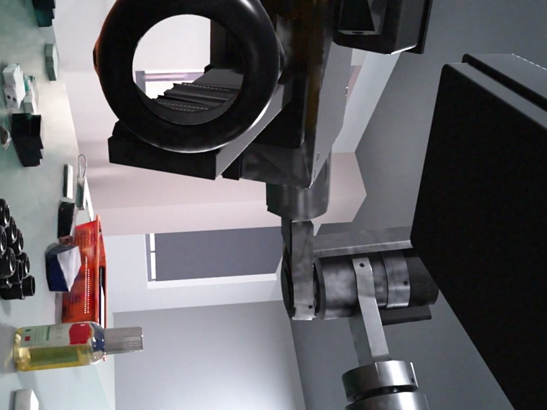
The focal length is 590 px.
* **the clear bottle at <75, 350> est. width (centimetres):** 7.1
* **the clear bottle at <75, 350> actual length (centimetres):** 14.2
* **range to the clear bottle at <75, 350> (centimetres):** 94.7
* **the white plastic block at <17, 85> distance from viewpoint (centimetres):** 99.2
